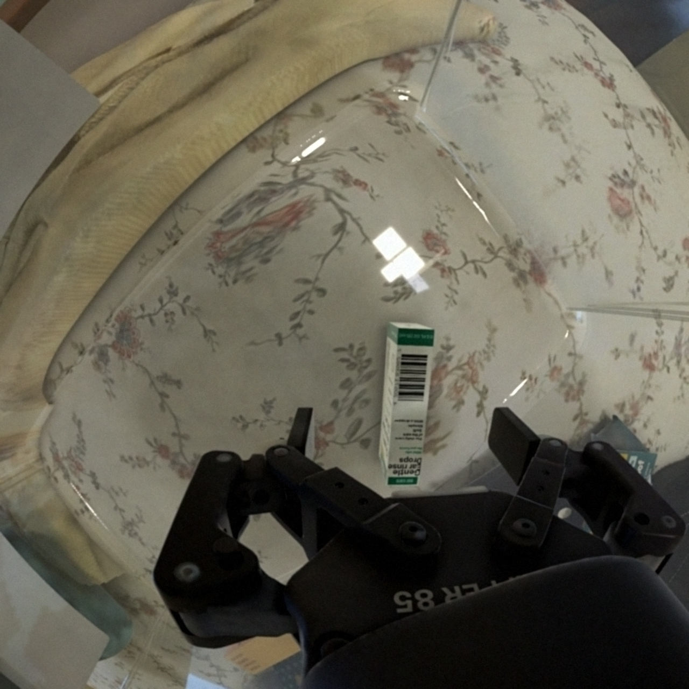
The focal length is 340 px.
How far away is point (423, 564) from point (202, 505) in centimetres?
5.7

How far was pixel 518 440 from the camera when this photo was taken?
12.5 centimetres

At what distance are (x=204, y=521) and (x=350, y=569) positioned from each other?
0.037m

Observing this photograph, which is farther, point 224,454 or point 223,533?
point 224,454

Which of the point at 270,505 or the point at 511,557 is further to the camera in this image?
the point at 270,505

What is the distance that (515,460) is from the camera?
0.125 metres

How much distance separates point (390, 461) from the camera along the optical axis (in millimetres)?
205

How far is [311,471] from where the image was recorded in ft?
0.316

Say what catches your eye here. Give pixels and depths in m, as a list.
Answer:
- small white box (403, 412): 0.200 m

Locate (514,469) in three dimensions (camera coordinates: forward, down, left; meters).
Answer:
(0.125, 0.052, -0.071)

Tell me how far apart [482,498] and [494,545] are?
22 mm

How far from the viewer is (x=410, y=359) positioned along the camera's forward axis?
19.6 cm

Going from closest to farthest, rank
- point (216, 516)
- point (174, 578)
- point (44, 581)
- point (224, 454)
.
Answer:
point (174, 578), point (216, 516), point (224, 454), point (44, 581)

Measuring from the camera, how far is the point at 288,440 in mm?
120

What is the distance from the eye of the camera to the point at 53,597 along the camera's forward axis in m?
0.154

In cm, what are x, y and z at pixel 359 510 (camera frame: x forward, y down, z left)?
(7.5, 4.0, -0.4)

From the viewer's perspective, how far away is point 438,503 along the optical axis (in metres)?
0.086
